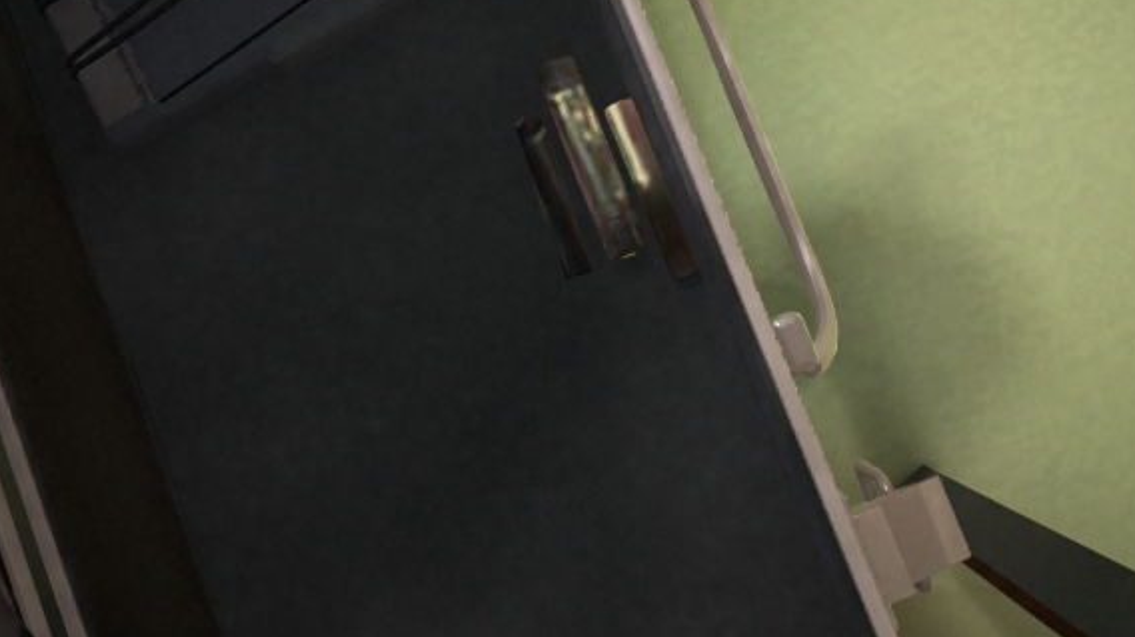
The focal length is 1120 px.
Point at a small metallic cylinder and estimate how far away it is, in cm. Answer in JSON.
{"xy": [562, 76], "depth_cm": 26.8}
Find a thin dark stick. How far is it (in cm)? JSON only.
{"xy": [550, 198], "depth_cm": 26.9}
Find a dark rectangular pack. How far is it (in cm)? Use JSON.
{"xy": [154, 14], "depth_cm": 26.9}
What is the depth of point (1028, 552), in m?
0.692
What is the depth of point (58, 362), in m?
0.244
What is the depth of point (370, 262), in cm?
27.7
